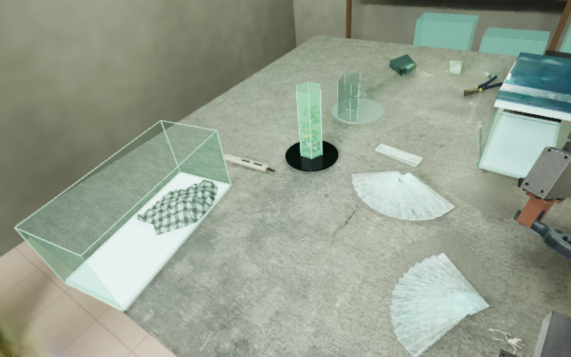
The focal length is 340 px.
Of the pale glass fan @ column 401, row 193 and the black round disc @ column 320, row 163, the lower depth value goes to the pale glass fan.
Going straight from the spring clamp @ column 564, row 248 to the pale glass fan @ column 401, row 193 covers 38.2 cm.
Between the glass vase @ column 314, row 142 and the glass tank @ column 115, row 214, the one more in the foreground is the glass tank.
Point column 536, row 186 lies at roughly 60.1 cm from the camera.
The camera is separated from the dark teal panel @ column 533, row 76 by 98.1 cm.
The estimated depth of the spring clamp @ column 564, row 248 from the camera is 59.2 cm.
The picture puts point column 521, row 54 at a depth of 110.2 cm.
